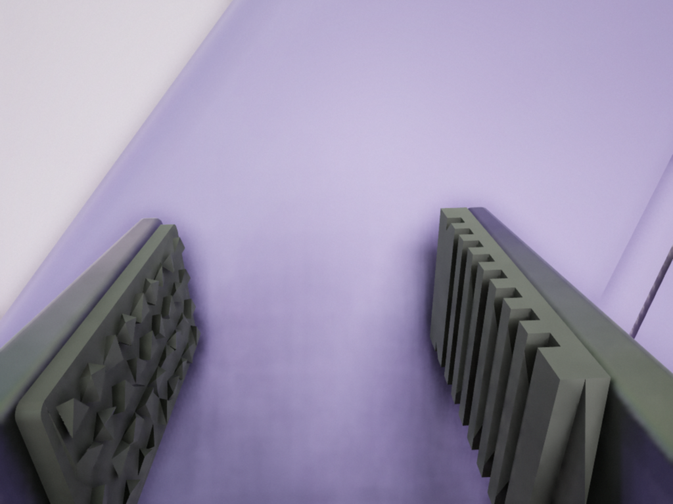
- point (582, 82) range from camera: 9.1 cm.
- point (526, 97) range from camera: 9.1 cm.
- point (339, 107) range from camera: 9.0 cm.
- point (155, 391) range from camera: 5.8 cm.
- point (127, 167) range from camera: 9.0 cm.
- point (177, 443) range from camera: 7.9 cm.
